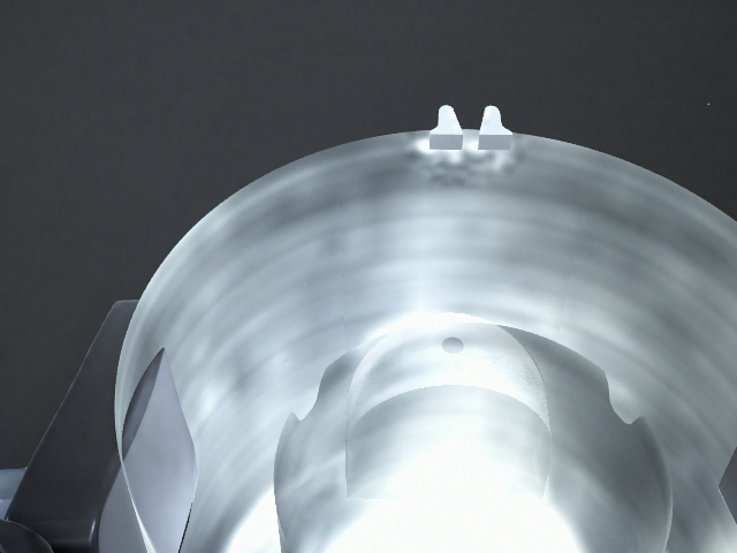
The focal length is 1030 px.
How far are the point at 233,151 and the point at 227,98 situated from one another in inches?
0.76

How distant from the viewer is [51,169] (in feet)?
0.70

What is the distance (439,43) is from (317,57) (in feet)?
0.09

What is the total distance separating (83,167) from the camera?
0.21 meters

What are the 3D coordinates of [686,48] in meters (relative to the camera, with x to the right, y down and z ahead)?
(0.072, -0.052, 0.234)

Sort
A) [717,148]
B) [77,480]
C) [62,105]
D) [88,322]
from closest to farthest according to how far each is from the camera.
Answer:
1. [77,480]
2. [88,322]
3. [717,148]
4. [62,105]

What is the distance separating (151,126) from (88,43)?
40mm

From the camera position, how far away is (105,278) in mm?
190

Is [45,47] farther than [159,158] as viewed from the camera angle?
Yes

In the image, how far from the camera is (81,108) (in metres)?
0.23

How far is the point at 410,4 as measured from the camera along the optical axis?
25.3 centimetres

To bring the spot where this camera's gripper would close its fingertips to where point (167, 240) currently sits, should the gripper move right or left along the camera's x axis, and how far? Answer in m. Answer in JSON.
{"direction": "left", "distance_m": 0.047}

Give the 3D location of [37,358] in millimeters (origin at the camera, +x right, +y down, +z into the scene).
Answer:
(-57, 14, 177)

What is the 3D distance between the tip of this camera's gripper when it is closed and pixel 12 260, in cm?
11.2

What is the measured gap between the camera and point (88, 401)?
8.7 centimetres

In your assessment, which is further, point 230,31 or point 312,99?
point 230,31

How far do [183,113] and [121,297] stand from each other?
56 mm

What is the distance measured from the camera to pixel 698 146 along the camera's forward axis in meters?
0.21

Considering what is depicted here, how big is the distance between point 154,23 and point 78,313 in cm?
9.7

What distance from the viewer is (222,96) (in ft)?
0.75

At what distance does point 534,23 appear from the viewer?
244mm

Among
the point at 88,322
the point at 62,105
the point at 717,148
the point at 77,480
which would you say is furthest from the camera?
the point at 62,105

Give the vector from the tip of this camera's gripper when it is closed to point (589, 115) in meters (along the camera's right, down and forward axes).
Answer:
(0.038, -0.043, 0.104)

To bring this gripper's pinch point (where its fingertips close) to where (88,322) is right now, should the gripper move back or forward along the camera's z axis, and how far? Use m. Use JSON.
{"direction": "forward", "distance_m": 0.069}

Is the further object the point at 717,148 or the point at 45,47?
the point at 45,47

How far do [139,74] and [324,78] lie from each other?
43 millimetres

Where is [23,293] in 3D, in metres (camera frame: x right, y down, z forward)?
(-0.063, 0.003, 0.188)
